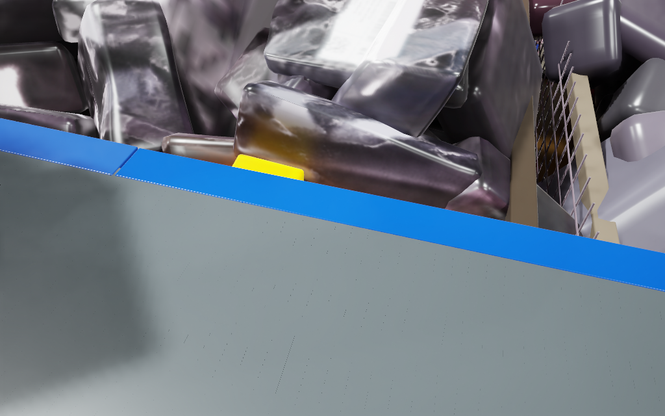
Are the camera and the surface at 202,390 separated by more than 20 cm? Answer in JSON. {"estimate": true}
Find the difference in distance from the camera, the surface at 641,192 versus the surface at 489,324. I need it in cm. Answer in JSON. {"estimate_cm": 27.1}
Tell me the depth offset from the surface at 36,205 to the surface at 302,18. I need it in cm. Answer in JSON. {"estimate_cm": 13.1}
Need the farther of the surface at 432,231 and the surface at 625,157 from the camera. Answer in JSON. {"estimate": "surface at 625,157"}
